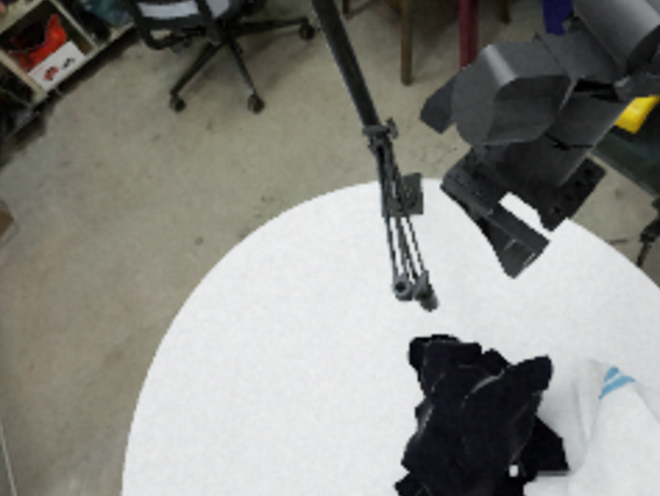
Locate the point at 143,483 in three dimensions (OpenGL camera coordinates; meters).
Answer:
(-0.310, -0.374, -0.919)

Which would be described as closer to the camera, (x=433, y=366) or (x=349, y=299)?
(x=433, y=366)

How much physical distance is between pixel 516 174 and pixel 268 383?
0.600m

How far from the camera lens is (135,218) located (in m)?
2.107

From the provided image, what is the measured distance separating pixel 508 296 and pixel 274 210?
117.9 cm

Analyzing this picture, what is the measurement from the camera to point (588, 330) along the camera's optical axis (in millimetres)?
814

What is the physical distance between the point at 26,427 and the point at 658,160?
2.006 metres

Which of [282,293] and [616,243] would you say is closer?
[282,293]

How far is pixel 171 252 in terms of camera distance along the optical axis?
198.6 cm

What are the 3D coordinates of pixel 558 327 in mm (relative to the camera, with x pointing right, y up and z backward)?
(325, -106, -827)

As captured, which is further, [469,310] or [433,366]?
[469,310]

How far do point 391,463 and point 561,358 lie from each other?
0.929 ft

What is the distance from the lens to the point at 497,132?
0.369 metres

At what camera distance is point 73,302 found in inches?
80.05

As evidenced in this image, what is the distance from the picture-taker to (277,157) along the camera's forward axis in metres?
2.011

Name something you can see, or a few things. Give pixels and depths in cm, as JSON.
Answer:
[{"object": "black cloth", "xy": [463, 416], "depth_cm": 66.3}]

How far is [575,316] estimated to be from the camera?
0.826 m

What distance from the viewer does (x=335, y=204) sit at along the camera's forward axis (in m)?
1.018
